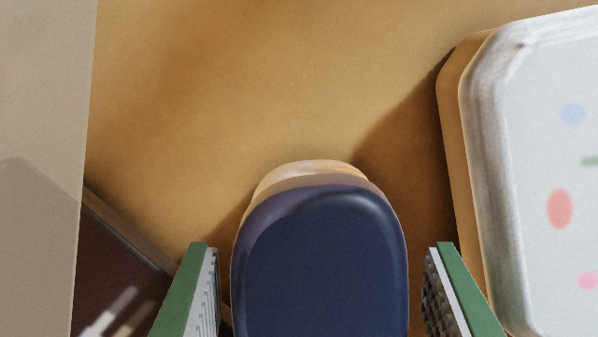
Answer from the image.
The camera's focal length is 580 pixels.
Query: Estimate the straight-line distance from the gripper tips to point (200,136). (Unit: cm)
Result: 5.8 centimeters
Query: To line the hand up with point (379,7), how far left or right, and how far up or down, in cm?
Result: right 1.9 centimeters; up 6.7 centimeters
